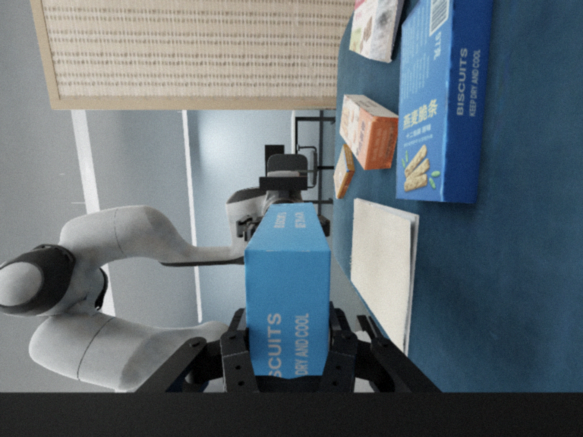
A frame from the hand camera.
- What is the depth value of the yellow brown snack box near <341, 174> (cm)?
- about 70.0 centimeters
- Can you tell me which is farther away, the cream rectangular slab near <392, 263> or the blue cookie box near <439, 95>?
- the cream rectangular slab
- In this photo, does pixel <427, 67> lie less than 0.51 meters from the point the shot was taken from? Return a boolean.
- true
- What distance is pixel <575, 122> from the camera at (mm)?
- about 161 millimeters
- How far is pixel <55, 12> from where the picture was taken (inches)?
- about 32.4 inches
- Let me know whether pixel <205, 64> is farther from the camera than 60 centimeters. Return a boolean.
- true
